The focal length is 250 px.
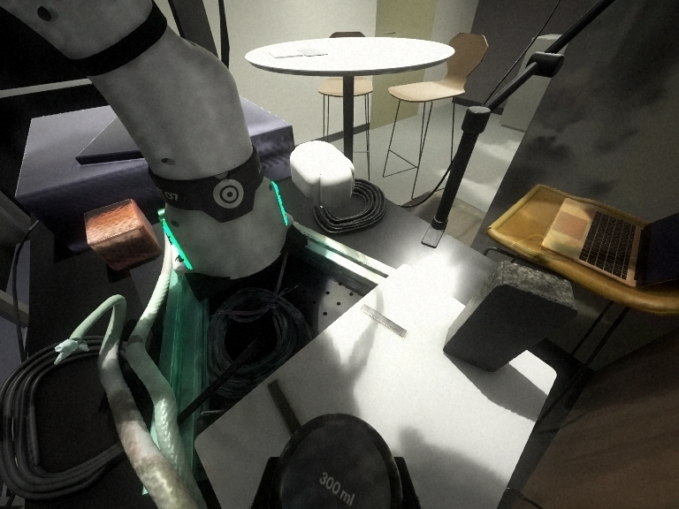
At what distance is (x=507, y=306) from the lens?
19.2 centimetres

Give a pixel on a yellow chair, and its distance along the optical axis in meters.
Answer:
(517,231), 0.785 meters

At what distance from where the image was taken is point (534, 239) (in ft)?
2.512

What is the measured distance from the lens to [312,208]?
536 millimetres

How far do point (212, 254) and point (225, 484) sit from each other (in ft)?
0.752

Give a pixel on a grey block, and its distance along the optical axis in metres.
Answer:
(506, 324), 0.205 metres

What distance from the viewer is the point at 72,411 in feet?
0.942

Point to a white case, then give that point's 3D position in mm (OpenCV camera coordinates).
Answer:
(317, 180), at (-40, -137, 470)

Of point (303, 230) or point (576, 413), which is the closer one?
point (303, 230)

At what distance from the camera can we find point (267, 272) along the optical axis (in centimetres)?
41.4

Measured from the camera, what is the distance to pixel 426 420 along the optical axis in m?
0.233

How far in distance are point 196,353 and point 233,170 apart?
0.206m

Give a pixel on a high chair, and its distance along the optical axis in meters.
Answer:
(420, 100), 1.674 meters

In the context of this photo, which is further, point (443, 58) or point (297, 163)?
point (443, 58)

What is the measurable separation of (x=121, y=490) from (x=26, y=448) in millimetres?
117

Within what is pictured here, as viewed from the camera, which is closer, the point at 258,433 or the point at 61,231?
the point at 258,433

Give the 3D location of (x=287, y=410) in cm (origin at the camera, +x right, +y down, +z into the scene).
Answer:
(-4.7, 14.3, 23.2)

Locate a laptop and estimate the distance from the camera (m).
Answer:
[597,235], 0.747 m

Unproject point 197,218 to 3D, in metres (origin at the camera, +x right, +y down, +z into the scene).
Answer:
(-0.161, -0.041, 0.287)

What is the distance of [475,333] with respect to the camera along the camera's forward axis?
0.230m

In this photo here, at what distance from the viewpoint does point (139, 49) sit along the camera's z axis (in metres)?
0.174

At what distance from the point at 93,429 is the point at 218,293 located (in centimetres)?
19.0
